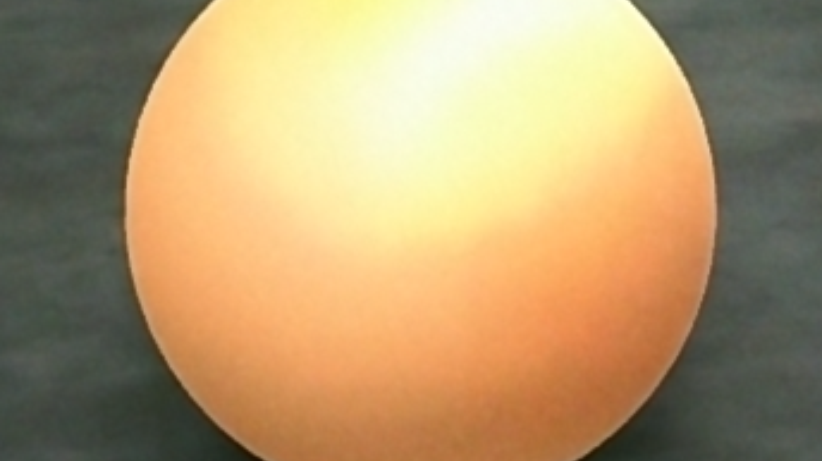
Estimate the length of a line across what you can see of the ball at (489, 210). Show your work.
True size ≈ 6.0 cm
Opposite edges: (127, 210), (716, 210)
Size in the image = 716 - 127 = 589 px
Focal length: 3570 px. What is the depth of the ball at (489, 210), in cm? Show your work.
Distance from the camera = focal length · true size / size in the image = 3570 · 6.0 / 589 = 36.4 cm
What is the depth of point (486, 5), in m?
0.36
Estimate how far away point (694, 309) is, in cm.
37.3
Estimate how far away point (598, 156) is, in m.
0.35
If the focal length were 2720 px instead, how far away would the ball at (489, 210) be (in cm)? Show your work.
Distance from the camera = focal length · true size / size in the image = 2720 · 6.0 / 589 = 27.7 cm
